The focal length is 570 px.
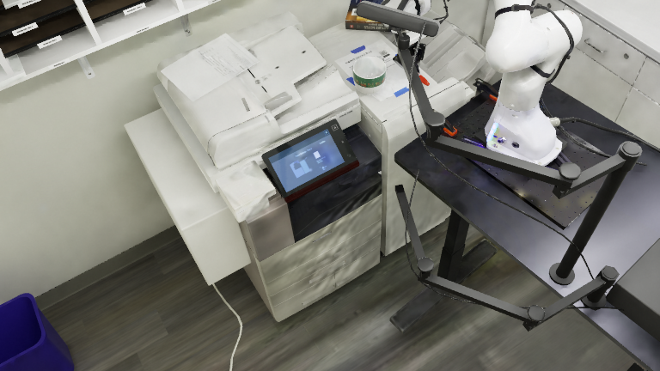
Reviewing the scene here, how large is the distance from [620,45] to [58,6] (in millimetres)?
2172

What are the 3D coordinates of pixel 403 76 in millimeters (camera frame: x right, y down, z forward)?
(270, -399, 2108)

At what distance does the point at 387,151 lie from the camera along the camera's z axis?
2061mm

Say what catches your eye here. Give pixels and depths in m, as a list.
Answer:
- office equipment [284, 76]: 1.969 m
- white paper [208, 72]: 1.958 m
- drawer [629, 70]: 2.469 m

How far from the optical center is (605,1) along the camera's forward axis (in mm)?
2528

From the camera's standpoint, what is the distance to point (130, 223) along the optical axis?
269.8 centimetres

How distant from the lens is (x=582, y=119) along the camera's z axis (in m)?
1.72

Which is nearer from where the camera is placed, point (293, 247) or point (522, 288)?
point (293, 247)

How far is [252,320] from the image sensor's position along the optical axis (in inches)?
104.01

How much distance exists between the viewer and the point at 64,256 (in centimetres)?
260.6

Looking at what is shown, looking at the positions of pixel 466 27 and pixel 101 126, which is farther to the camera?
pixel 466 27

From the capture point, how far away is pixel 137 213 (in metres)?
2.68

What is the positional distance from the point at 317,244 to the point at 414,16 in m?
1.20

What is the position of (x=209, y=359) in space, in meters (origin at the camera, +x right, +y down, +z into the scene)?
(-0.535, 0.772, 2.544)

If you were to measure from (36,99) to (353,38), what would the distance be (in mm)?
1185

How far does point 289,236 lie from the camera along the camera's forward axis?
2053 millimetres

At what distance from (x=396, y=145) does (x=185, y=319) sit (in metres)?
1.34

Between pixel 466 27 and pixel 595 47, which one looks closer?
pixel 595 47
